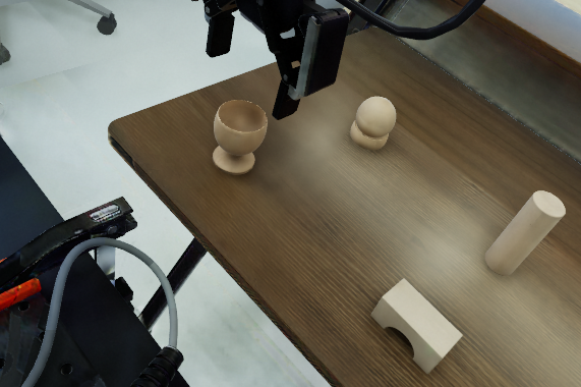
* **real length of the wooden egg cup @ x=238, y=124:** 0.071 meters
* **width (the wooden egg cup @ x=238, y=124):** 0.045 meters
